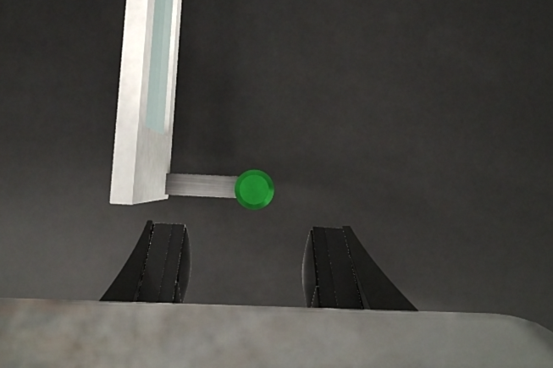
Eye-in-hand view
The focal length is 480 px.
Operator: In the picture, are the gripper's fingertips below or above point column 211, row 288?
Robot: In the picture, the gripper's fingertips are above point column 211, row 288.
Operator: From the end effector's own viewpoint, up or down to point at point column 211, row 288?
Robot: Shift down.
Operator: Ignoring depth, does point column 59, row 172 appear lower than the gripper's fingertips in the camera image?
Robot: No.
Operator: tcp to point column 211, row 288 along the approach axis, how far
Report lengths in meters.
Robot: 0.067 m from the fingertips.
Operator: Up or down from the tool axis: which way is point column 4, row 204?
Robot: Go down.
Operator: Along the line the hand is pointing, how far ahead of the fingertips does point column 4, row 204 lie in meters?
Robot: 0.092 m in the pointing direction.
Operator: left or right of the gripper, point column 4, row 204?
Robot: I'm going with left.
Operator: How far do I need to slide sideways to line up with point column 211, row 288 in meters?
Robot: 0.022 m to the left, more or less.
